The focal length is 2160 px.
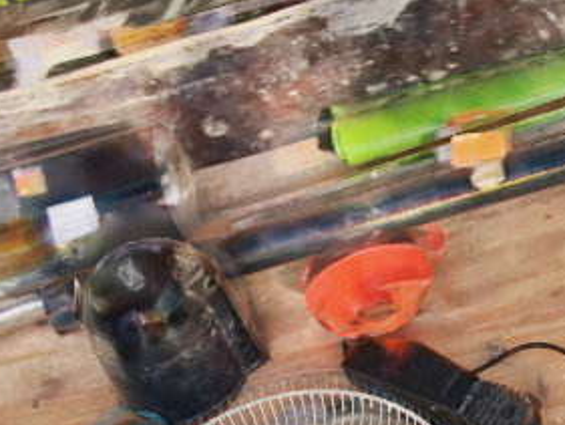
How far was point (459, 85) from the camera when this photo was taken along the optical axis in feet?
6.61

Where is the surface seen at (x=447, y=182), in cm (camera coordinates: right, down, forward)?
(14.9, -2.7, 194.6)

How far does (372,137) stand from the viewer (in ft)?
6.60

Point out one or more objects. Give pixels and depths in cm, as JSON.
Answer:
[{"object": "long green tube", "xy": [421, 113], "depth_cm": 200.7}]

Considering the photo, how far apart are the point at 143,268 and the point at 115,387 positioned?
12.8 cm

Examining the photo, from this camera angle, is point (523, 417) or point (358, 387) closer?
point (523, 417)

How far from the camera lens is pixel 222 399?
6.334ft

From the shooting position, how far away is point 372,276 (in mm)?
1953

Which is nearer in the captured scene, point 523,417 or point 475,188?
point 523,417

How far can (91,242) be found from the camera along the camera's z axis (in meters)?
2.00

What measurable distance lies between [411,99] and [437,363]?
30.1 centimetres

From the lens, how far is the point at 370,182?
2.00 m

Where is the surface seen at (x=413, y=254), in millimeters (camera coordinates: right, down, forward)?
(116, 38, 1925)

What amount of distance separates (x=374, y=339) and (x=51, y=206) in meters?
0.34

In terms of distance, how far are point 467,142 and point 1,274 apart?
1.477ft

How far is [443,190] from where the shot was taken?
1.95 m

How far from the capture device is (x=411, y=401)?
1840 mm
